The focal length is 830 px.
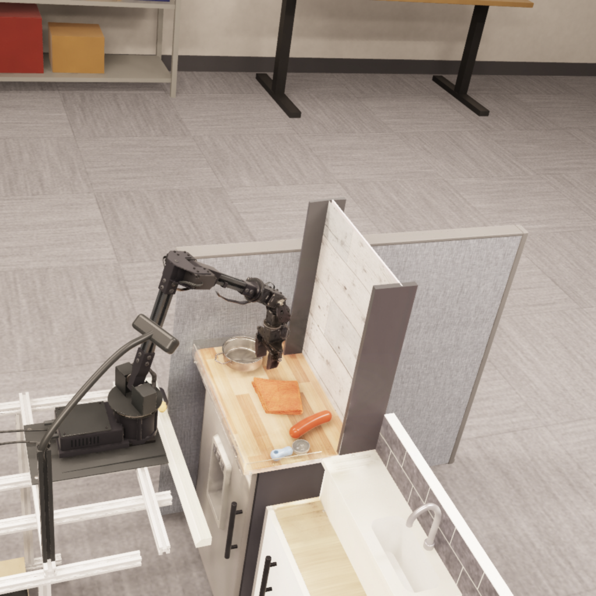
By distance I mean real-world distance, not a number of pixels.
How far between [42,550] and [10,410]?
1.431ft

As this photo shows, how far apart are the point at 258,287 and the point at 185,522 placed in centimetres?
89.8

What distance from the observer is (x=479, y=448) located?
106.05 inches

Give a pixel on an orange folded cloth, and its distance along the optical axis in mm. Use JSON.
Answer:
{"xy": [283, 394], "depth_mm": 1840}

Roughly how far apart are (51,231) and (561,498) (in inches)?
87.44

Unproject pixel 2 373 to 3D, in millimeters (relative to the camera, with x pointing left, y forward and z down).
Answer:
(950, 2682, 243)

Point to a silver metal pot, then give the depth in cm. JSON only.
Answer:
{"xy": [237, 359], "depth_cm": 193.0}

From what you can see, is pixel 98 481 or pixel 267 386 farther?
pixel 98 481

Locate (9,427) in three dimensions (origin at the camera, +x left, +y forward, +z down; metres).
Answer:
(0.862, 2.486, 0.386)

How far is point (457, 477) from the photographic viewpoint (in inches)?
101.13

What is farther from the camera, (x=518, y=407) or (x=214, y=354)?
(x=518, y=407)

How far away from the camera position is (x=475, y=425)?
2787 mm

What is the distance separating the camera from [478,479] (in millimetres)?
2575

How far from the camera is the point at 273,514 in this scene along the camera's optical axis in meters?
1.715

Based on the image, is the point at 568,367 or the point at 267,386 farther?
the point at 568,367

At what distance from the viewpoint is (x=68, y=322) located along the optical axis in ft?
9.690

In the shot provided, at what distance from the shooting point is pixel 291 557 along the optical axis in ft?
5.350

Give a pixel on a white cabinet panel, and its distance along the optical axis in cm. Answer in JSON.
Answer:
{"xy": [279, 561], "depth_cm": 168.0}

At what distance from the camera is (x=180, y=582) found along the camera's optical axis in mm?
2117

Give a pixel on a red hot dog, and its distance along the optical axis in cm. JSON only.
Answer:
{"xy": [295, 429], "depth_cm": 172.3}

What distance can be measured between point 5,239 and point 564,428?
7.378ft
